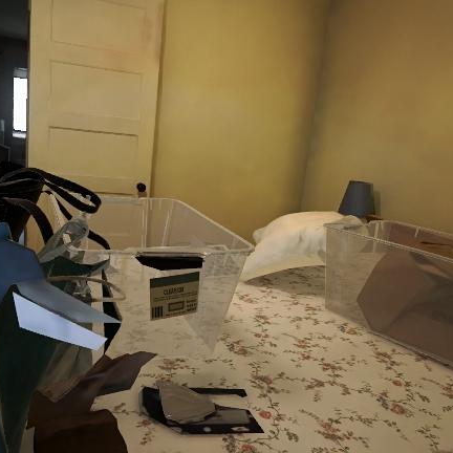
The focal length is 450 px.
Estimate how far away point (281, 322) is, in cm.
125.2
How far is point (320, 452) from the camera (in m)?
0.750
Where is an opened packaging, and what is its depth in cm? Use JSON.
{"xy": [175, 402], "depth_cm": 80.7}
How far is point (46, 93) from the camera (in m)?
2.488
